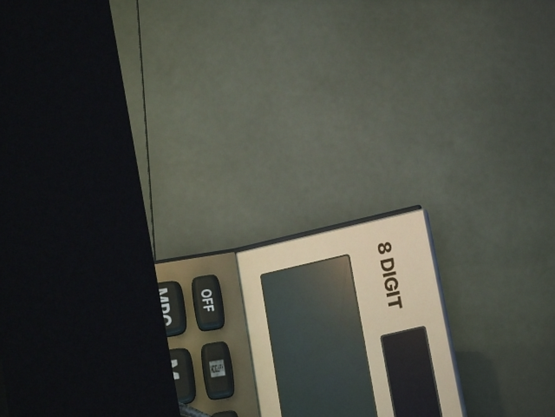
Input: The point at (510,308) from the point at (536,325), distance (cm)?
Output: 0.8 cm
Input: From the point at (182,312), how far is the point at (319,81) (cm)?
Output: 10.3 cm
Input: Give the depth of the point at (532,158) relative to the camera. In cm, please.
Output: 51.7 cm
Input: Determine whether the point at (125,303) is positioned farther from the camera than the point at (536,325).
Output: No
Input: What distance is there between the point at (532,158) and the point at (201,201) (cm)?
Output: 9.4 cm
Input: How much distance separates the camera from the point at (201,201) (cm)?
Output: 51.2 cm
Input: How far is the point at (319,81) from me, looking through this camera (cm)?
Output: 52.7 cm
